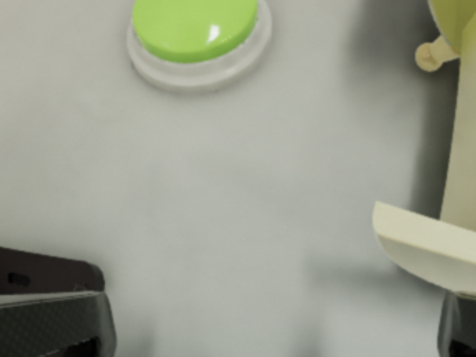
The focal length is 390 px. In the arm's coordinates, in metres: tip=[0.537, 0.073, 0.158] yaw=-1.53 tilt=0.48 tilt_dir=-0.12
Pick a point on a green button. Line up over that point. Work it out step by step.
Green button: at (228, 18)
Where the gripper would land: (268, 314)
Error right in the picture ≈ -0.024 m
Error up in the picture ≈ 0.140 m
Picture right, in the arm's axes = (cos(yaw), sin(yaw)) = (cos(-1.53), sin(-1.53)) = (0.041, -0.999)
Picture up, in the arm's axes = (-sin(yaw), cos(yaw)) = (0.999, 0.041)
Move = error right × picture right + error up × picture up = -0.024 × (0.041, -0.999) + 0.140 × (0.999, 0.041) = (0.139, 0.030) m
Target = tip + move = (0.537, 0.073) + (0.139, 0.030) = (0.676, 0.103) m
Length of the move = √(0.139² + 0.030²) = 0.142 m
Already lined up (within 0.02 m)? 0.142 ≥ 0.02, so no
